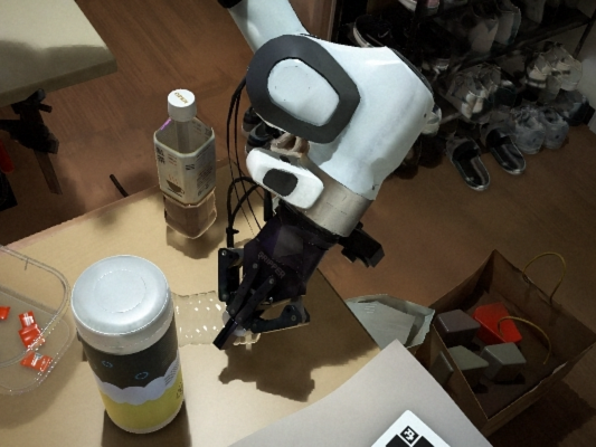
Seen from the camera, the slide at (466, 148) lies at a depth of 202 centimetres.
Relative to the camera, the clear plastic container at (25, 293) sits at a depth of 79 centimetres.
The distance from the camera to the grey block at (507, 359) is 133 centimetres.
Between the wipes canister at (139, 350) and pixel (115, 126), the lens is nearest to the wipes canister at (139, 350).
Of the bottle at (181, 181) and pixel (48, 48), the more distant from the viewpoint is pixel (48, 48).
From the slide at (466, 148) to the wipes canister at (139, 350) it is 164 centimetres.
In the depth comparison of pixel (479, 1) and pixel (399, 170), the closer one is pixel (479, 1).
